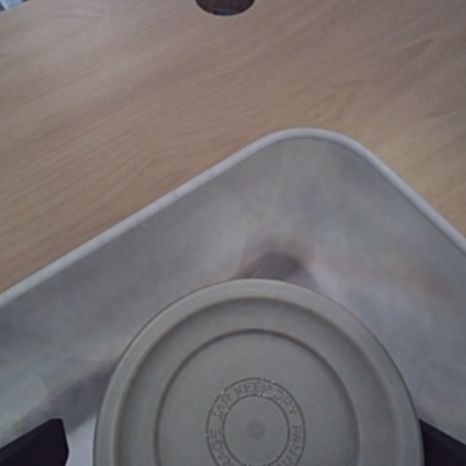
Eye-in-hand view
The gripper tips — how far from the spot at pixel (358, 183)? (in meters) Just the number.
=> 0.091
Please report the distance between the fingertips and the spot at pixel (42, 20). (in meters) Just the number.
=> 0.324
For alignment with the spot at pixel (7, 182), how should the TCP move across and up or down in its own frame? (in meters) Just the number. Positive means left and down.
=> (0.138, -0.061)
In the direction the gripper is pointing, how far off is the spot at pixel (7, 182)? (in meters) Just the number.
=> 0.137
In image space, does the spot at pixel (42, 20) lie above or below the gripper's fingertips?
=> above
